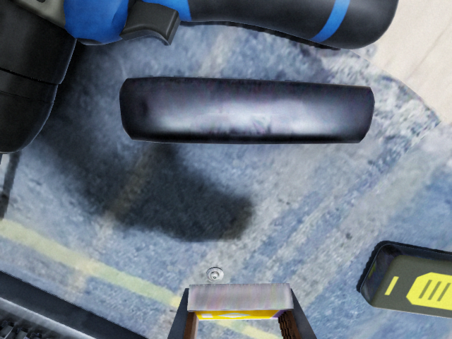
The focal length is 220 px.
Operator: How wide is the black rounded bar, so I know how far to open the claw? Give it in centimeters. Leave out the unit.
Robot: 4.4
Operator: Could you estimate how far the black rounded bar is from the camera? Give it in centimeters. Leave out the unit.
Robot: 14.4
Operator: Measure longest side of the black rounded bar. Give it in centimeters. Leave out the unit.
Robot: 17.2
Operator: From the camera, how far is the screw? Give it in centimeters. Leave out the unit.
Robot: 20.5
